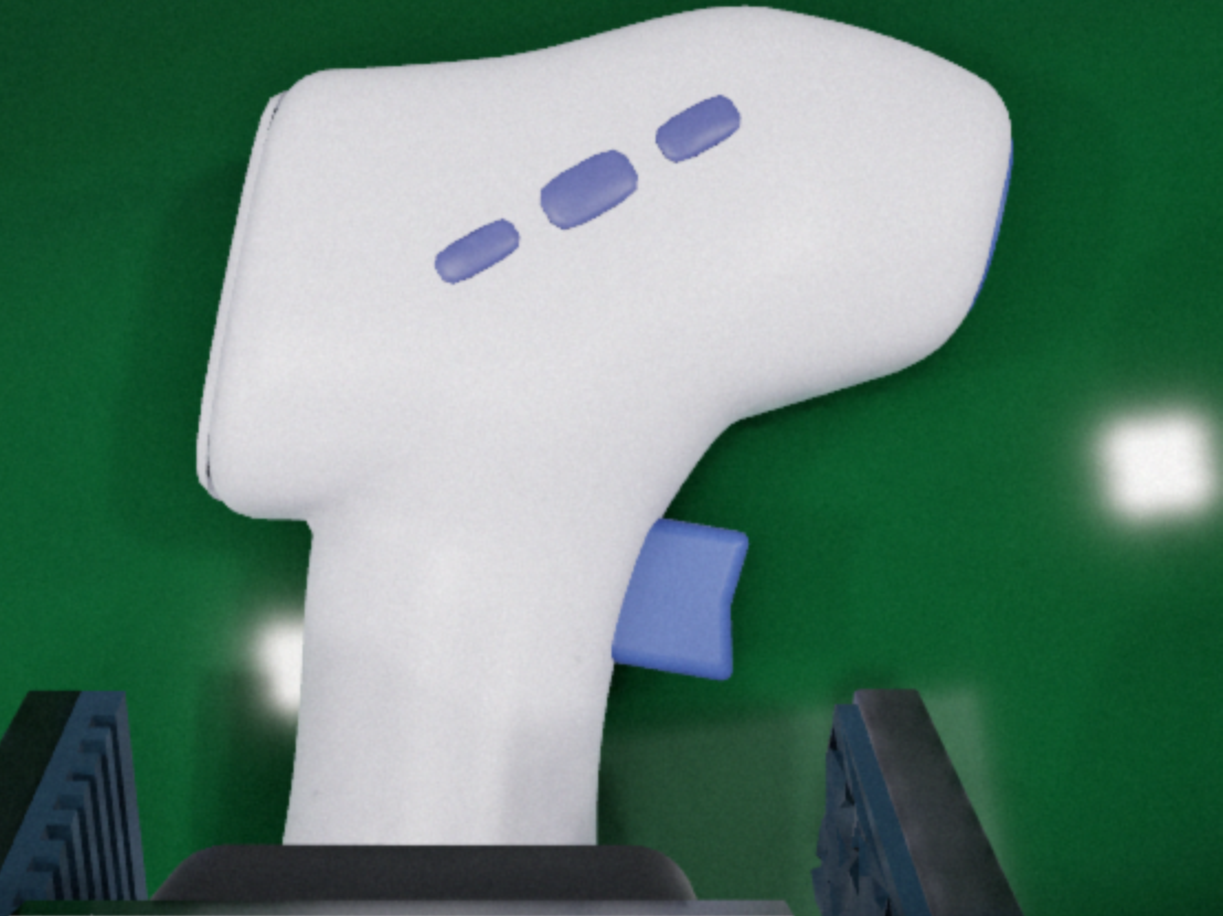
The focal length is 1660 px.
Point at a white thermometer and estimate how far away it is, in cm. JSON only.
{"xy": [564, 323], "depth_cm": 17.6}
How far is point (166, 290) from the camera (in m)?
0.213
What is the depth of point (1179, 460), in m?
0.211
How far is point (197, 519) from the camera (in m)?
0.210
